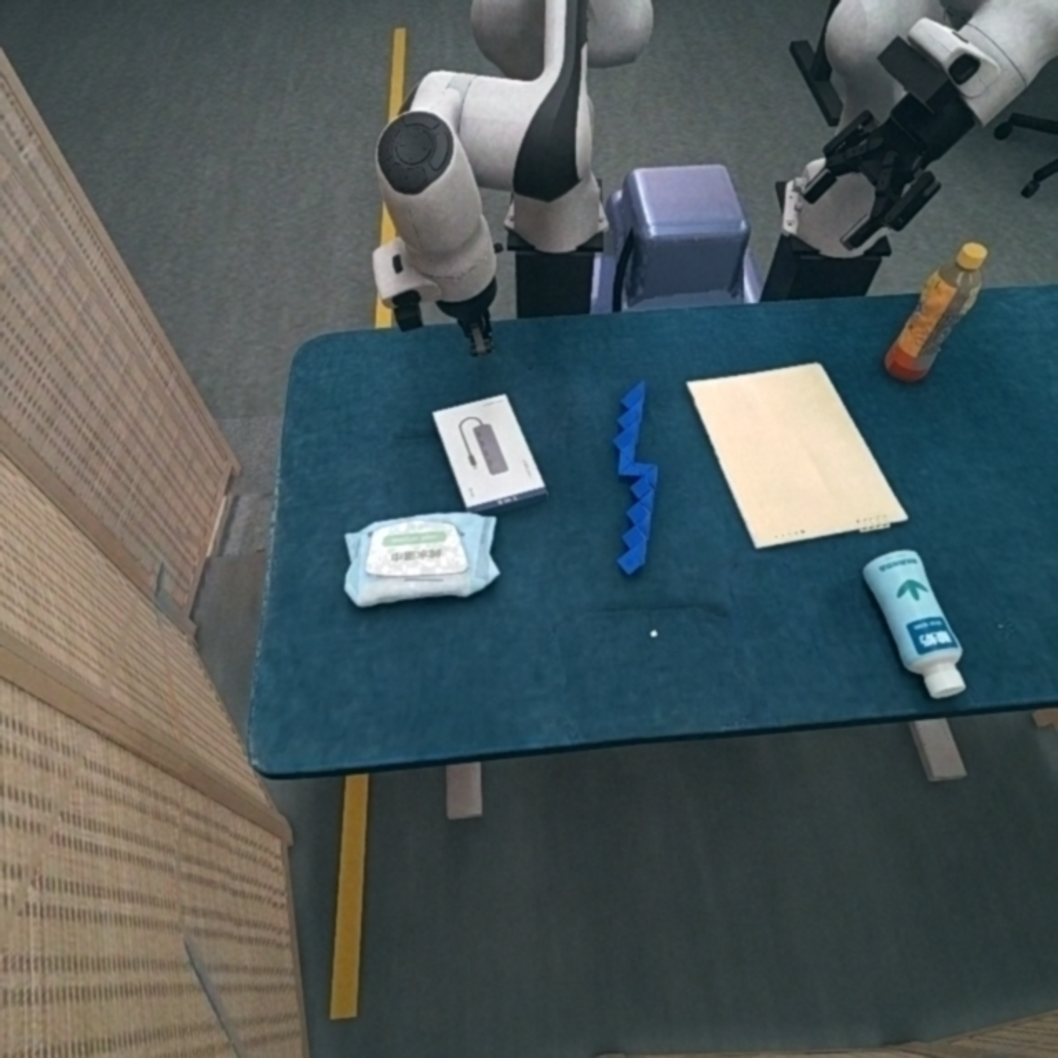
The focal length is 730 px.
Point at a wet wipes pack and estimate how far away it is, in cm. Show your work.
Location: (456, 569)
Endpoints: (350, 565), (488, 551)
Span in the image = √((488 - 350)² + (565 - 551)²) = 139 px
Actual span ≈ 17.5 cm
Depth = focal length · actual span / span in the image = 730 · 17.5 / 139 = 91.9 cm
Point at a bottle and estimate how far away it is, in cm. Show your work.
Location: (927, 638)
Endpoints: (885, 554), (939, 671)
Span in the image = √((939 - 885)² + (671 - 554)²) = 129 px
Actual span ≈ 14.6 cm
Depth = focal length · actual span / span in the image = 730 · 14.6 / 129 = 82.6 cm
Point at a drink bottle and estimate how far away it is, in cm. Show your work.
Location: (931, 324)
Endpoints: (902, 379), (963, 267)
Span in the image = √((963 - 902)² + (379 - 267)²) = 128 px
Actual span ≈ 18.5 cm
Depth = focal length · actual span / span in the image = 730 · 18.5 / 128 = 105.5 cm
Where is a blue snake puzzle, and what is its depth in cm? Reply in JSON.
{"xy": [645, 489], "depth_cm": 98.1}
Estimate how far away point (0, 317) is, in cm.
109.3
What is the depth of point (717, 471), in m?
1.034
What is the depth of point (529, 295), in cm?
136.8
